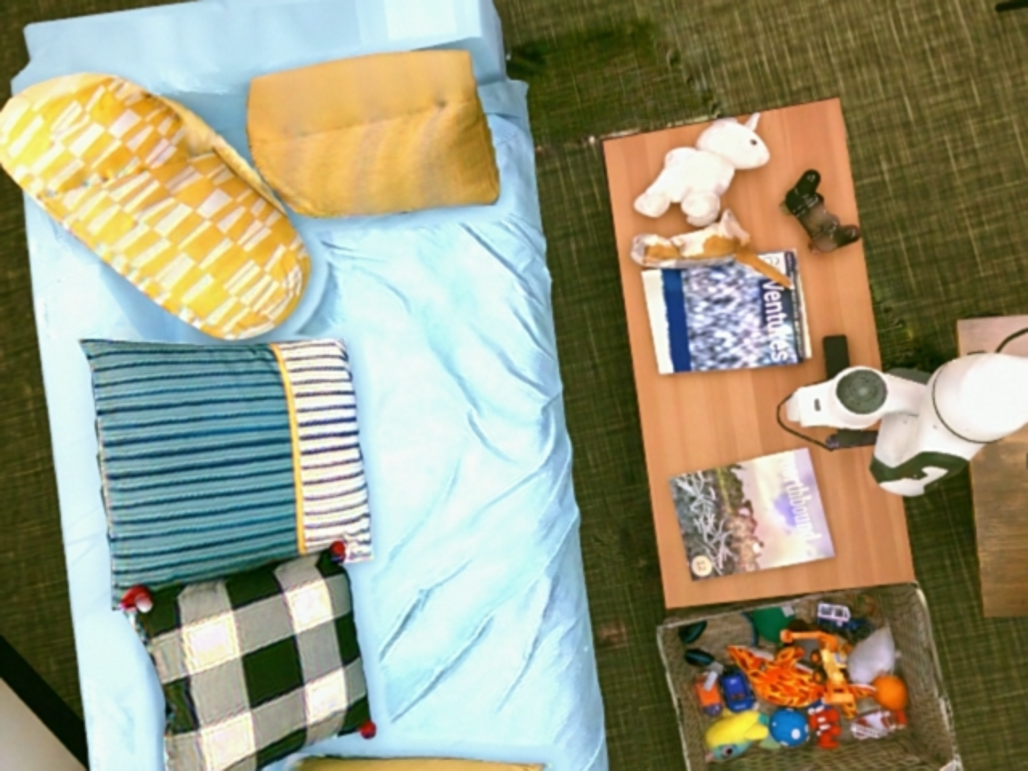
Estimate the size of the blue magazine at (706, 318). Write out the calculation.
True span ≈ 26.7 cm
Endpoints: (652, 326), (798, 307)
Apparent span = √((798 - 652)² + (326 - 307)²) = 147 px
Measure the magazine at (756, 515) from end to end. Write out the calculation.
True span ≈ 25.6 cm
Endpoints: (681, 532), (820, 501)
Apparent span = √((820 - 681)² + (532 - 501)²) = 142 px
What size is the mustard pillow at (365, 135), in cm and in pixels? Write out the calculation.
True span ≈ 45.2 cm
Endpoints: (249, 147), (488, 124)
Apparent span = √((488 - 249)² + (147 - 124)²) = 240 px
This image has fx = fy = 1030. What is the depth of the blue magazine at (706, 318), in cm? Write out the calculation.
Distance = focal length × true span / apparent span = 1030 × 26.7 / 147 = 187.1 cm
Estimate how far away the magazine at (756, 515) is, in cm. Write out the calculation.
Distance = focal length × true span / apparent span = 1030 × 25.6 / 142 = 185.7 cm
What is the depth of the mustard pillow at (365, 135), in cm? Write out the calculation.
Distance = focal length × true span / apparent span = 1030 × 45.2 / 240 = 194.0 cm
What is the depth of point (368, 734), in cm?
197.8
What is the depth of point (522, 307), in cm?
201.9
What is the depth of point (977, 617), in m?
2.240
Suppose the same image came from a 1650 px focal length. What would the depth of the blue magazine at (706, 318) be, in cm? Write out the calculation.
Distance = focal length × true span / apparent span = 1650 × 26.7 / 147 = 299.7 cm
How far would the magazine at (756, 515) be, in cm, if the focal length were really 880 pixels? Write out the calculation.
Distance = focal length × true span / apparent span = 880 × 25.6 / 142 = 158.6 cm
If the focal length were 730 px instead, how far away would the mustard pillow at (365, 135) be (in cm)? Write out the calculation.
Distance = focal length × true span / apparent span = 730 × 45.2 / 240 = 137.5 cm
